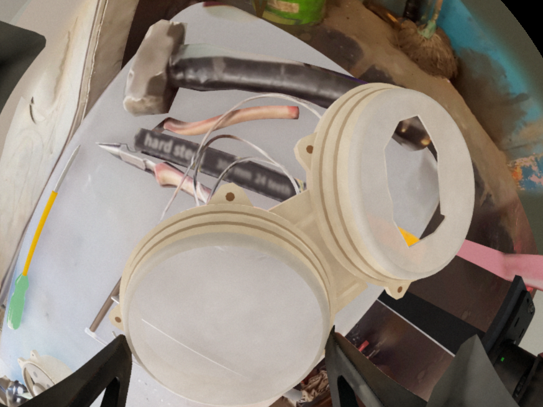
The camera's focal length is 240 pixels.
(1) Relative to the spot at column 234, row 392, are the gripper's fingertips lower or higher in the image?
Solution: The gripper's fingertips are higher in the image.
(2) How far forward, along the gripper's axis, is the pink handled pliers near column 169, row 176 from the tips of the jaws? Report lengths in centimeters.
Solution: That'd be 13.4cm.
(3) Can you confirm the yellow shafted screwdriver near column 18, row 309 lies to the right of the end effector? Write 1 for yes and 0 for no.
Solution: 0
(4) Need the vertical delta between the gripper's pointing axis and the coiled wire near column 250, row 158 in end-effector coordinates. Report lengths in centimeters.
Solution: 5.6cm up.
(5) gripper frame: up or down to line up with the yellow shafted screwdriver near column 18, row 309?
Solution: It's down.
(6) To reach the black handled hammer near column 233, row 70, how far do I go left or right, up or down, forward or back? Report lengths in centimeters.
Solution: About 0.2cm right, 12.7cm up and 13.8cm forward.
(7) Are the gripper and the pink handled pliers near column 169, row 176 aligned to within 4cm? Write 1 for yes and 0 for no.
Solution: 0
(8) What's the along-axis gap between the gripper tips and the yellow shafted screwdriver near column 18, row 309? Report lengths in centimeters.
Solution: 8.4cm forward.
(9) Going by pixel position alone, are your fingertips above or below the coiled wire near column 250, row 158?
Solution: The fingertips appear below the coiled wire near column 250, row 158 in the photo.
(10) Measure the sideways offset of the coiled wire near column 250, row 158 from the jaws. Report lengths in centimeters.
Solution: Something like 1.5cm right.
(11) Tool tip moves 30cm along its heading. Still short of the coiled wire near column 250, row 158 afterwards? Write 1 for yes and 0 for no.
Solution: 0
